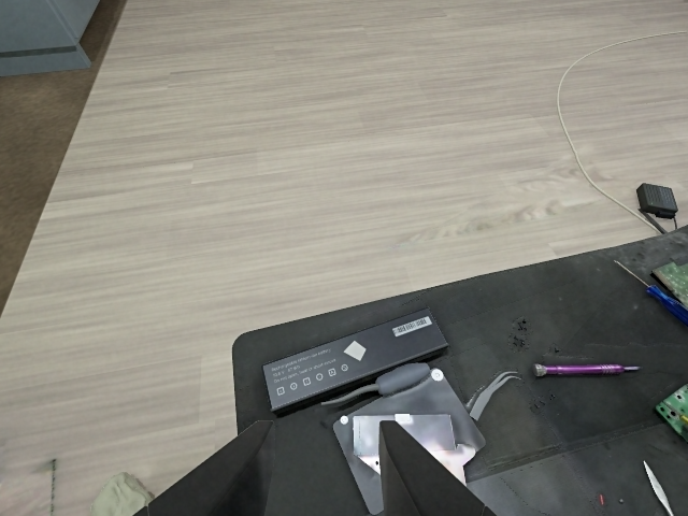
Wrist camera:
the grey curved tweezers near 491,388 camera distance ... 369 mm.
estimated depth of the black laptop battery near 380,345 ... 381 mm.
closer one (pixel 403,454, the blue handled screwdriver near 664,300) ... Pixel 403,454.
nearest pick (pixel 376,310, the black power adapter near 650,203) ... Pixel 376,310.
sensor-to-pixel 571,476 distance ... 325 mm.
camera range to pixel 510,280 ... 447 mm.
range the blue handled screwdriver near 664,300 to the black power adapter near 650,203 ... 627 mm.
